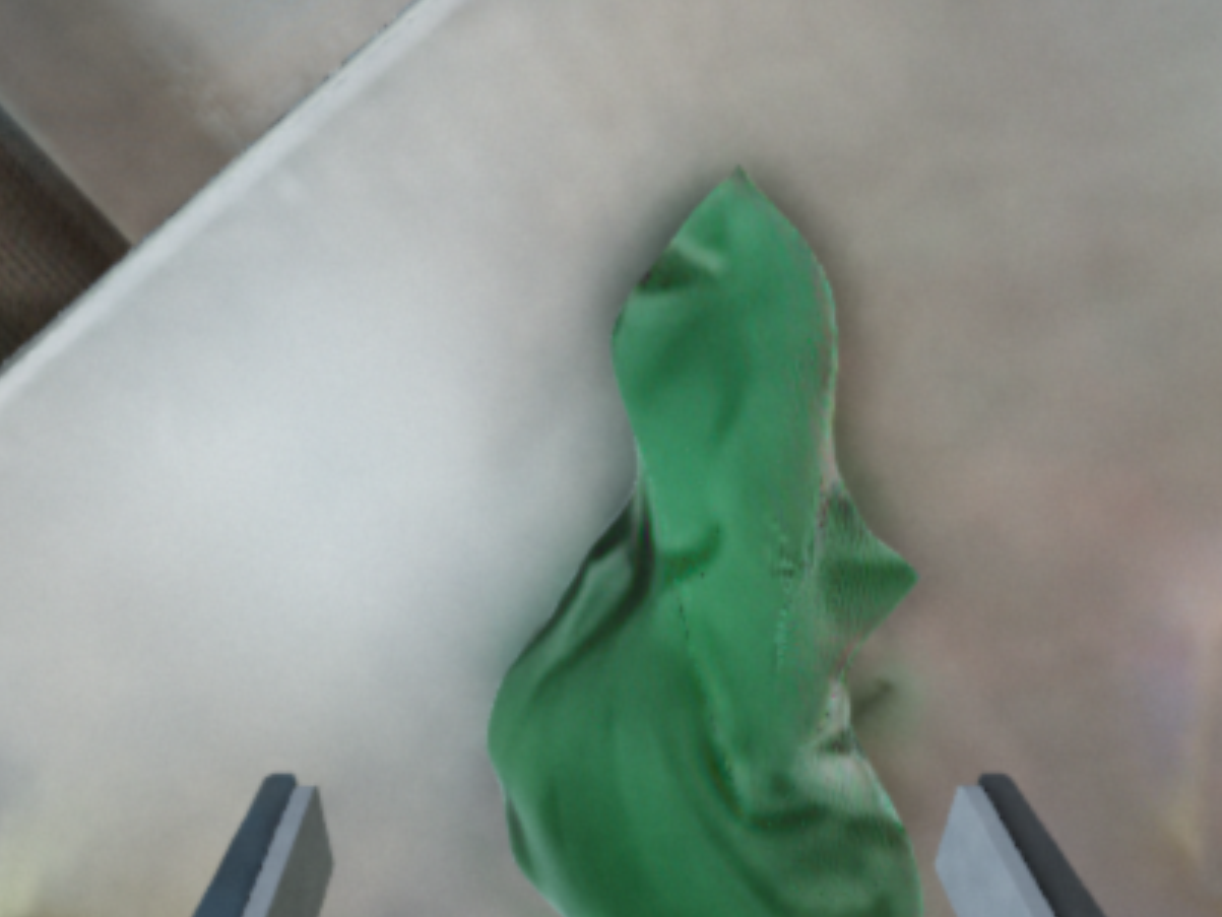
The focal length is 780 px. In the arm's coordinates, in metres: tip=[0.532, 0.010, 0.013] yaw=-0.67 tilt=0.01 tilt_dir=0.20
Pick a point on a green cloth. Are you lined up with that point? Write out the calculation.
Green cloth: at (705, 705)
Where the gripper would land: (624, 682)
Error right in the image ≈ 0.013 m
Error up in the image ≈ 0.005 m (measured parallel to the ground, though from here the point appears below the landing spot)
Image right, in the arm's axes = (cos(yaw), sin(yaw)) = (cos(-0.67), sin(-0.67)) = (0.784, -0.621)
Image up, in the arm's axes = (-sin(yaw), cos(yaw)) = (0.621, 0.784)
Move = error right * image right + error up * image up = 0.013 * (0.784, -0.621) + 0.005 * (0.621, 0.784) = (0.013, -0.004) m
Target = tip + move = (0.532, 0.010) + (0.013, -0.004) = (0.545, 0.006) m
Length of the move = sqrt(0.013^2 + (-0.004)^2) = 0.014 m
Lined up (within 0.02 m)? 0.014 < 0.02, so yes
